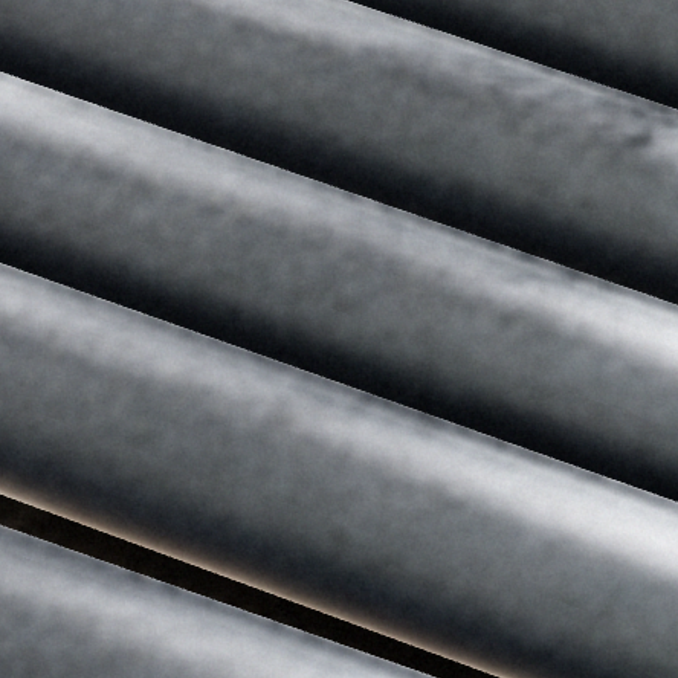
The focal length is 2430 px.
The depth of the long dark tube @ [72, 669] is 23.4 cm.
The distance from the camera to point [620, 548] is 23.2 cm.
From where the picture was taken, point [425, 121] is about 26.4 cm away.
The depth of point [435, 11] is 27.9 cm.
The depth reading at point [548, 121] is 26.0 cm.
